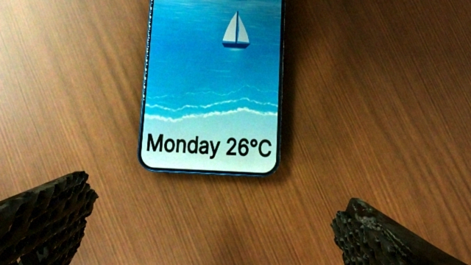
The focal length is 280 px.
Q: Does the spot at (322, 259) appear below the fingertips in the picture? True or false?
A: True.
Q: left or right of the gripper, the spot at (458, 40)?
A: Easy: right.
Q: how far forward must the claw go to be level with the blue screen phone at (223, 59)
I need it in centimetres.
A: Around 8 centimetres forward.
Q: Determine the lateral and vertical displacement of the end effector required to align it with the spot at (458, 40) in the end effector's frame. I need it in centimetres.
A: You'd move 15 centimetres right and 3 centimetres up.
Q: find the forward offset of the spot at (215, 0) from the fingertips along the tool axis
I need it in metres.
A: Roughly 0.10 metres.
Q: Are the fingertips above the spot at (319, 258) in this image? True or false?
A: True.
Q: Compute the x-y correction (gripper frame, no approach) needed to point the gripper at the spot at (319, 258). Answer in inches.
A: The gripper should go 2 inches right and 3 inches down.
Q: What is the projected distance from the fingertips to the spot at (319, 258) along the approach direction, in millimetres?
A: I'd say 28 millimetres.
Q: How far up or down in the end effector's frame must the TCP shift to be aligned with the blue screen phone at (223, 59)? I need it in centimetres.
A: It's 3 centimetres up in the gripper's frame.
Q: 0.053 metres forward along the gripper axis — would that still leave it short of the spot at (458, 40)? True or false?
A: true
